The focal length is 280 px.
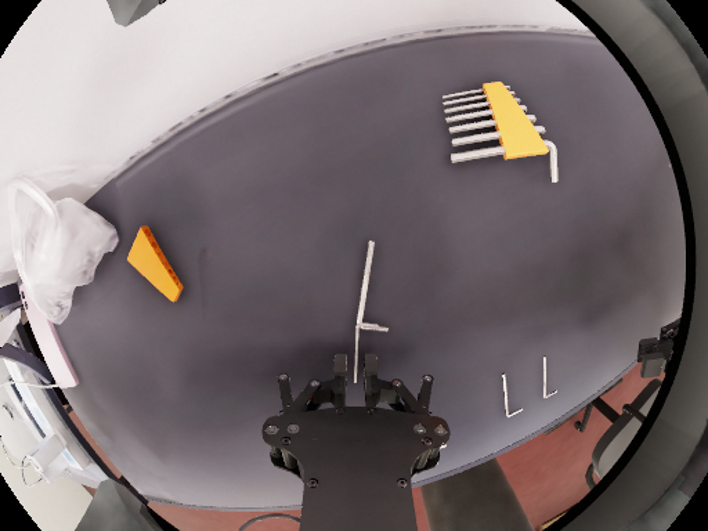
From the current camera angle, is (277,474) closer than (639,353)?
No

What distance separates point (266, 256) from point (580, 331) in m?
0.288

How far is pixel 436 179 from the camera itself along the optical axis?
181mm

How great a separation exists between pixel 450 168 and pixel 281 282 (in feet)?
0.467

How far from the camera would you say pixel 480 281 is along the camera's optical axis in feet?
0.639

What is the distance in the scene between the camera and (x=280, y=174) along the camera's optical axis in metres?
0.180

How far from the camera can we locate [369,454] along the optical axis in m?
0.104

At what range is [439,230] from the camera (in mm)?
188

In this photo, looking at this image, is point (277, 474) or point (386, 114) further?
point (277, 474)

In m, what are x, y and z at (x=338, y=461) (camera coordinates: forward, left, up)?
(0.100, 0.007, -0.083)

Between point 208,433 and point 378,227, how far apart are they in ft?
0.835

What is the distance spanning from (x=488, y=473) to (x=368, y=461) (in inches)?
17.56

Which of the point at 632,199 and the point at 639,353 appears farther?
the point at 632,199

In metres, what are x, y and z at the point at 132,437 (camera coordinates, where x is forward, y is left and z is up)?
(0.229, 0.278, -0.216)

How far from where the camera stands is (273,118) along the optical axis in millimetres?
172

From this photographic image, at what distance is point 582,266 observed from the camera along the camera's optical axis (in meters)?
0.194

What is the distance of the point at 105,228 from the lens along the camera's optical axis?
0.555 feet
